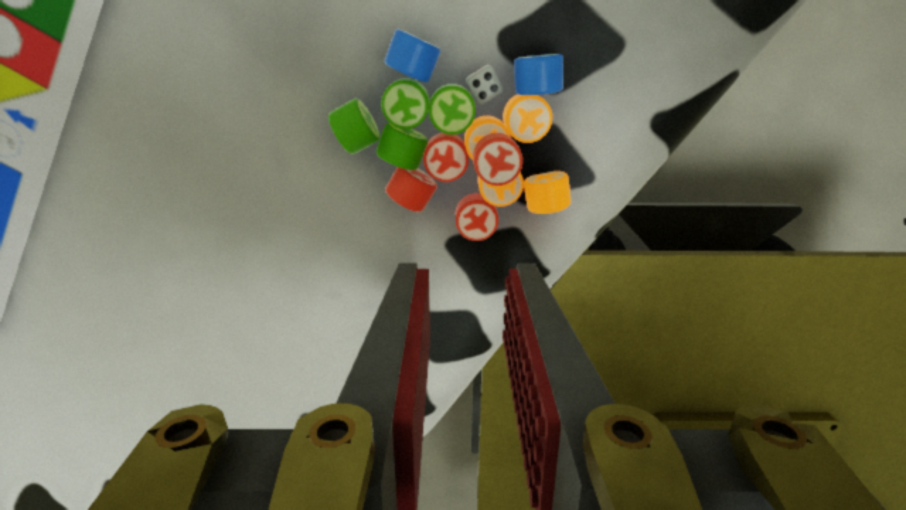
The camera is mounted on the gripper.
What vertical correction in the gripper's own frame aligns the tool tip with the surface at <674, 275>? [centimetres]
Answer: It's 11.6 centimetres down in the gripper's frame.
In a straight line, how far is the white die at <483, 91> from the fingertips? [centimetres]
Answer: roughly 5.6 centimetres
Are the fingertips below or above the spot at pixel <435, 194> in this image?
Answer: In the image, the fingertips are below the spot at pixel <435, 194>.
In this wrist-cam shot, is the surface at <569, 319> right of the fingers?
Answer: yes
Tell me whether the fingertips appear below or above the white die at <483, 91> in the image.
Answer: In the image, the fingertips are below the white die at <483, 91>.
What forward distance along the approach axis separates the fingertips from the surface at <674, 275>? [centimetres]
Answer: 26.4 centimetres or so.
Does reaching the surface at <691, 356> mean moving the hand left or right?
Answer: Confirmed: right.
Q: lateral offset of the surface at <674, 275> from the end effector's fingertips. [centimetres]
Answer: 18.2 centimetres to the right, roughly.
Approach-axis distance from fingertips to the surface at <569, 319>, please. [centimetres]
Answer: The surface at <569, 319>: 26.3 centimetres.
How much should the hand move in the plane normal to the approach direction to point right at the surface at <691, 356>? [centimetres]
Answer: Shift 21.1 centimetres to the right and 19.7 centimetres down.
